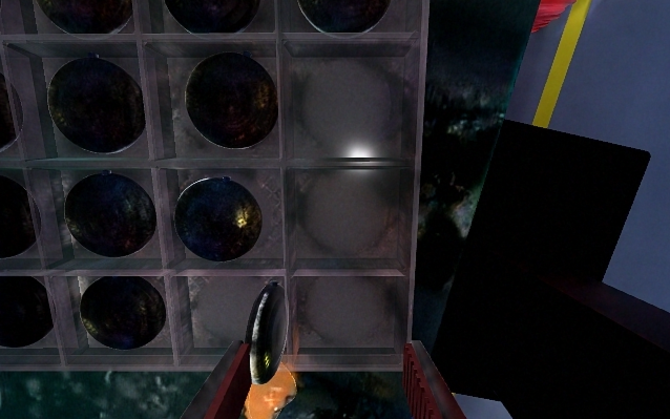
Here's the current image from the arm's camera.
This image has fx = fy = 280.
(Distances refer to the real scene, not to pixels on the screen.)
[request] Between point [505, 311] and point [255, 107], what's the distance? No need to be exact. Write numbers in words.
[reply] thirty-three centimetres
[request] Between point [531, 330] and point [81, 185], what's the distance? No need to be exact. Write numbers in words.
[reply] thirty-seven centimetres
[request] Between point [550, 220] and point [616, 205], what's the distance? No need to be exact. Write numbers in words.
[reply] thirteen centimetres
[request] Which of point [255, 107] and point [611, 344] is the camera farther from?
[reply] point [611, 344]
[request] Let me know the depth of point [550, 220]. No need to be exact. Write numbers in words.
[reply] fifty-four centimetres
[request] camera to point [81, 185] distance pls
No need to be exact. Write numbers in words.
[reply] fourteen centimetres
